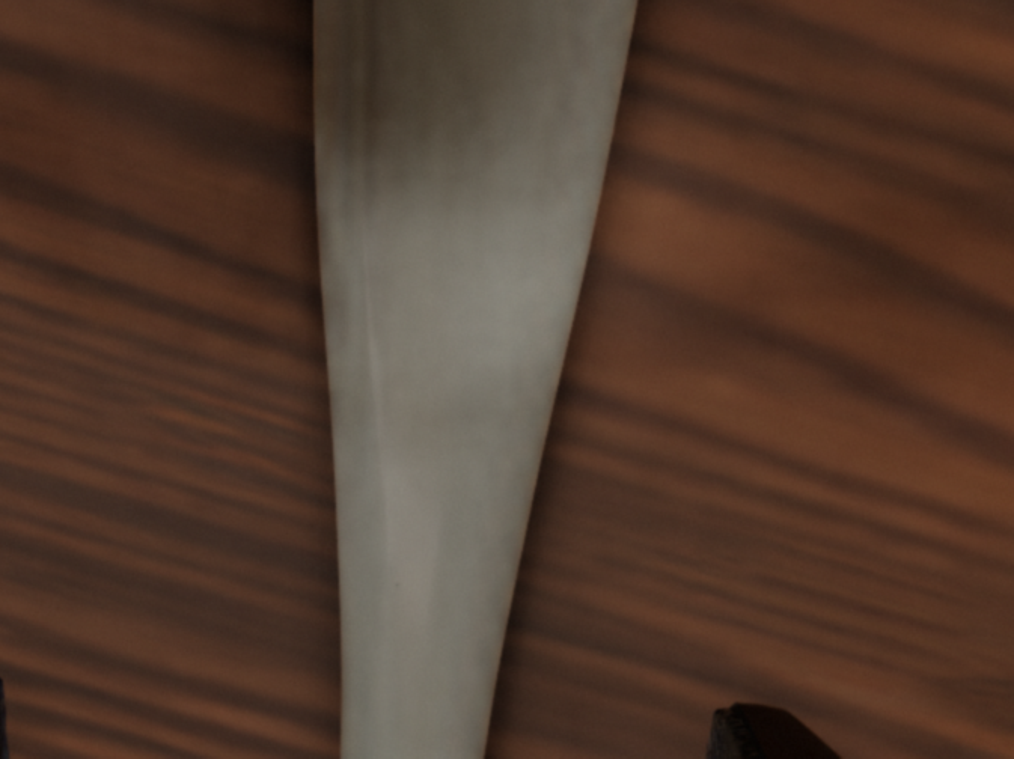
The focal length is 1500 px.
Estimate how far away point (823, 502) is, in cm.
12.3
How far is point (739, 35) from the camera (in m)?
0.109
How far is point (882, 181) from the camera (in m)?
0.113
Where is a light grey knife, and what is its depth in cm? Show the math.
Position in the image: (475, 115)
Opposite edges: (318, 240), (590, 240)
Span in pixels = 590 - 318 = 272 px
True span ≈ 1.9 cm
Distance = focal length * true span / span in pixels = 1500 * 1.9 / 272 = 10.5 cm
